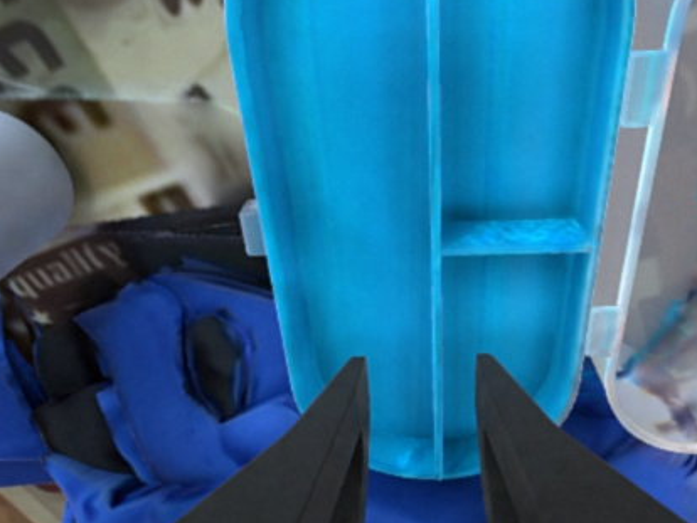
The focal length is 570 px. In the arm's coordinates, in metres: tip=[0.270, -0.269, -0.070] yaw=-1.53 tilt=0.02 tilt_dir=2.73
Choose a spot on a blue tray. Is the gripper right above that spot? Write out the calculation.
Blue tray: at (401, 100)
Where the gripper would land: (421, 316)
Gap right in the image: about -0.003 m
Gap up in the image: about 0.052 m
Image right, in the arm's axes = (cos(yaw), sin(yaw)) = (cos(-1.53), sin(-1.53)) = (0.041, -0.999)
Image up, in the arm's axes = (-sin(yaw), cos(yaw)) = (0.999, 0.041)
Move = gap right * image right + gap up * image up = -0.003 * (0.041, -0.999) + 0.052 * (0.999, 0.041) = (0.052, 0.005) m
Target = tip + move = (0.270, -0.269) + (0.052, 0.005) = (0.322, -0.264) m
Distance to move = sqrt(0.052^2 + 0.005^2) = 0.052 m
Lined up (within 0.02 m)? 0.052 >= 0.02, so no
